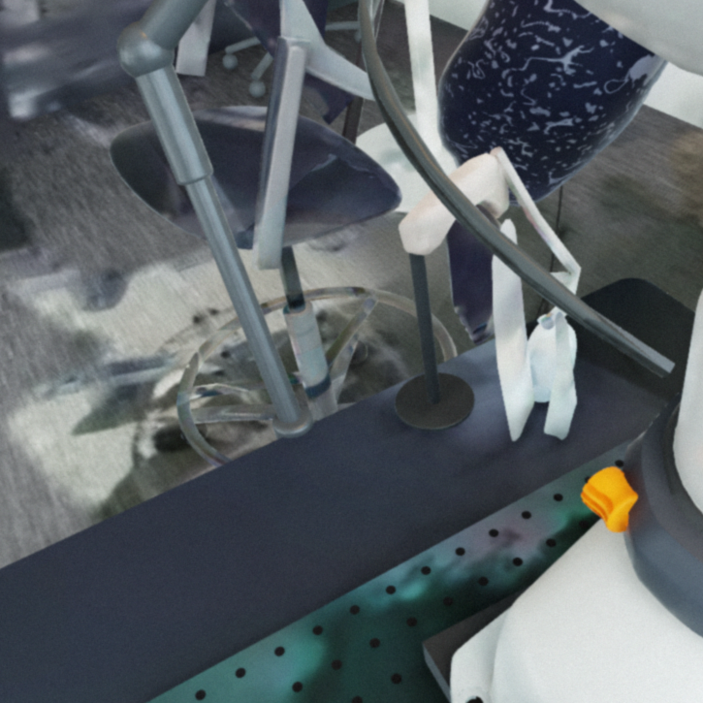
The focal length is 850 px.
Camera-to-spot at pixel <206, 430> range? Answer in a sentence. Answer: The spot at pixel <206, 430> lies at roughly 182.9 centimeters from the camera.
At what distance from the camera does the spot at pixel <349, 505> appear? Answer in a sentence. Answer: Seen from the camera, the spot at pixel <349, 505> lies at a depth of 58.2 centimeters.
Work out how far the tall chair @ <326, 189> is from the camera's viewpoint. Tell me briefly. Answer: The depth of the tall chair @ <326, 189> is 122.1 centimeters.
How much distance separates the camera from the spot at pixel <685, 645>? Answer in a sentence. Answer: Measured from the camera, the spot at pixel <685, 645> is 31.9 centimeters away.
